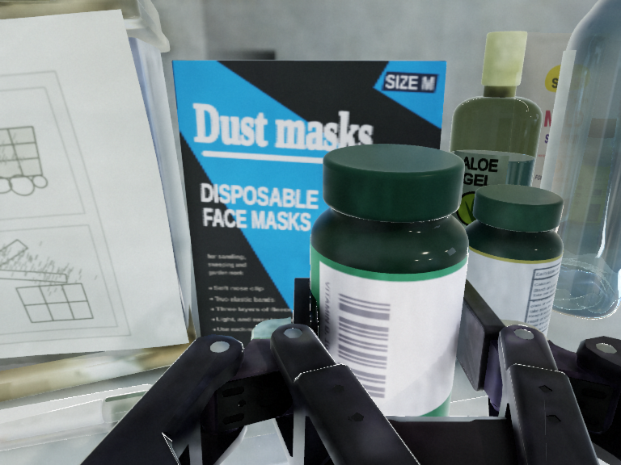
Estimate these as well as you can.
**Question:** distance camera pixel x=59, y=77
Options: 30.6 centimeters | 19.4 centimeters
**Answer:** 19.4 centimeters

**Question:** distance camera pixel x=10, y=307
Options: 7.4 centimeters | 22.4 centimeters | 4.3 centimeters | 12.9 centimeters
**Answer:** 22.4 centimeters

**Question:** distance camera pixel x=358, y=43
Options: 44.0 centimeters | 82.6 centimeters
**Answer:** 44.0 centimeters

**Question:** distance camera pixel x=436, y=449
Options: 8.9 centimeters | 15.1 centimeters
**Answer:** 8.9 centimeters

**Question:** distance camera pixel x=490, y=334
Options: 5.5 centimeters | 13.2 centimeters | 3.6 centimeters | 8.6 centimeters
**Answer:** 13.2 centimeters

